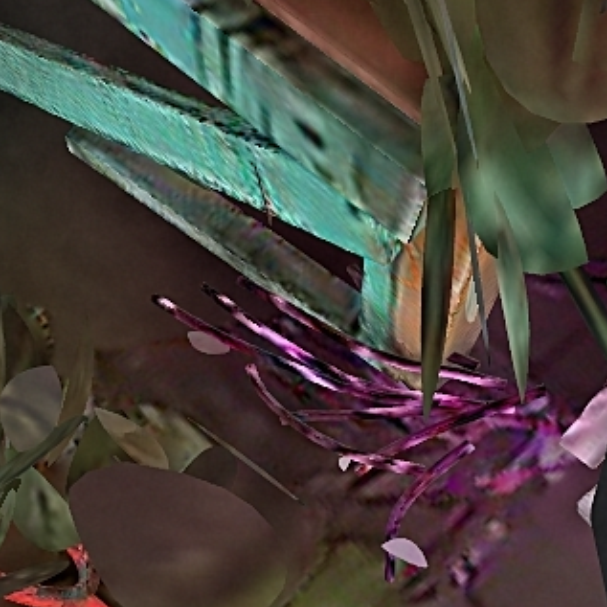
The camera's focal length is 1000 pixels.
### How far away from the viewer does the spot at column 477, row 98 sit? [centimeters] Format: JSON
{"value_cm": 18.1}

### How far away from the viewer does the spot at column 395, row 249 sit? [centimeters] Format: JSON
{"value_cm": 28.9}

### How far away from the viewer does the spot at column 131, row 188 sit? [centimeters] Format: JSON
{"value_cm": 42.9}

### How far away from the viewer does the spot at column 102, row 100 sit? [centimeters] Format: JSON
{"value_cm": 34.3}

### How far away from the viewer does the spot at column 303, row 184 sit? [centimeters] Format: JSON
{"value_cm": 28.6}

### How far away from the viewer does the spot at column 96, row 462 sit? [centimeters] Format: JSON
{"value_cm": 41.3}

